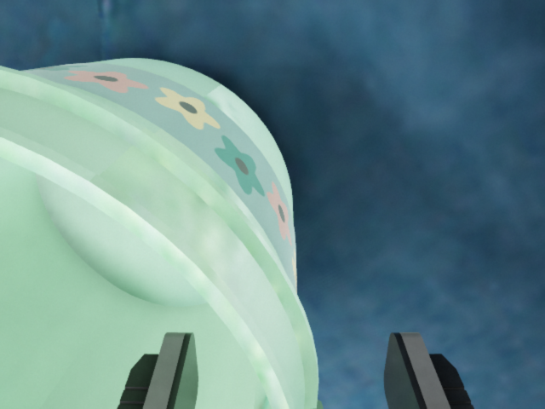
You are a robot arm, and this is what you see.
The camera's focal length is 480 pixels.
(1) Which sits further from the lens, the spot at pixel (520, 331) or the spot at pixel (74, 186)? Answer in JSON.
Solution: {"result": "spot at pixel (520, 331)"}
(2) Distance of the spot at pixel (21, 205) from the lens? I need it in millimetres. Answer in JSON.
Solution: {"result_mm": 205}
(3) Compute the norm of the vector from the spot at pixel (21, 205) to the spot at pixel (22, 319). I need it in millimetres. Answer in JSON.
Solution: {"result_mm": 47}
(4) The spot at pixel (415, 378) and the spot at pixel (129, 241): how much farther off is the second one? I need it in millimetres. Answer in JSON.
Solution: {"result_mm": 112}
(5) What's the camera depth reading for the spot at pixel (22, 319)? I need it in millimetres. Answer in JSON.
Solution: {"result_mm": 195}
(6) Please tell me the depth of the spot at pixel (169, 173) as seen from the camera. I need it in millimetres. Answer in JSON.
Solution: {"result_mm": 92}
(7) Please compute the straight-line distance between the spot at pixel (520, 331) and the spot at pixel (415, 378). I need it in millimetres. Answer in JSON.
Solution: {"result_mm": 137}
(8) The spot at pixel (74, 186) and the spot at pixel (129, 241): distance? I need it in millimetres. Answer in JSON.
Solution: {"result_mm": 149}
